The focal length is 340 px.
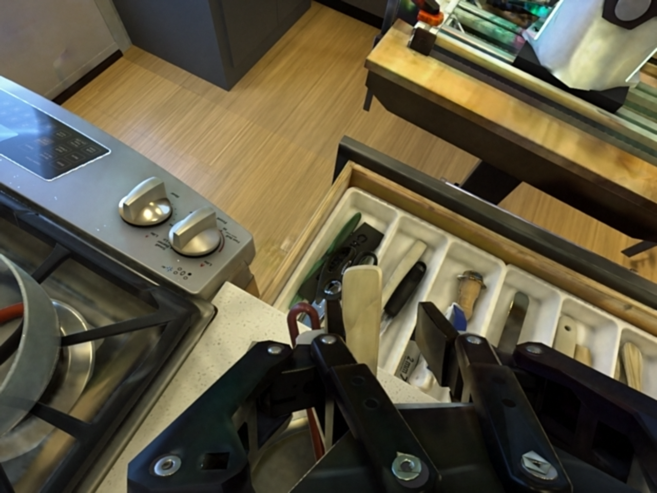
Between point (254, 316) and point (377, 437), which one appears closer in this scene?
point (377, 437)

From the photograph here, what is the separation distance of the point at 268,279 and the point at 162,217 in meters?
0.965

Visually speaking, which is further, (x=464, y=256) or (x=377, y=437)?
(x=464, y=256)

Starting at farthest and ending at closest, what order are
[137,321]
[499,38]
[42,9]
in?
[42,9] > [499,38] > [137,321]

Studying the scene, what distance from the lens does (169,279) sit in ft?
1.138

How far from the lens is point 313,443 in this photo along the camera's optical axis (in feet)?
0.789

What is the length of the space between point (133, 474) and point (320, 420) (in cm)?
5.9

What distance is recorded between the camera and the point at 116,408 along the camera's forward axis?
288 millimetres

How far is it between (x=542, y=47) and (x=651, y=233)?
0.349 meters

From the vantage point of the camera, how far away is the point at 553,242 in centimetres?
49.5

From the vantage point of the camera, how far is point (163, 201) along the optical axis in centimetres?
39.4

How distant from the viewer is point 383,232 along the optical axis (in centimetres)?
60.4

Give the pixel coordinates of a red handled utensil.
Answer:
(293,313)

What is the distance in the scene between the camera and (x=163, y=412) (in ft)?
1.077

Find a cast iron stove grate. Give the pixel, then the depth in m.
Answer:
[86,436], 0.277 m

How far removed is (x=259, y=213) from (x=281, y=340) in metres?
1.137

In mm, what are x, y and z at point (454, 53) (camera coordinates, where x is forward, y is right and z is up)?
(572, 210, 321)

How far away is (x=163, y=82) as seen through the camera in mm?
1697

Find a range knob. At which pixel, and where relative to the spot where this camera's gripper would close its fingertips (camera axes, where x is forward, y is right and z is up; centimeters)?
(191, 235), offset (19.4, -16.7, 4.6)

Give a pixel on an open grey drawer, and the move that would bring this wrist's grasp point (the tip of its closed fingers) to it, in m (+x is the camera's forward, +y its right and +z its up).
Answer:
[409, 190], offset (0.376, 0.105, 0.123)

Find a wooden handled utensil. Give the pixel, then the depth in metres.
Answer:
(470,286), 0.544 metres

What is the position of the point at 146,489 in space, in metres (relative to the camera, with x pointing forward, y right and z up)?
(0.065, -0.034, -0.046)
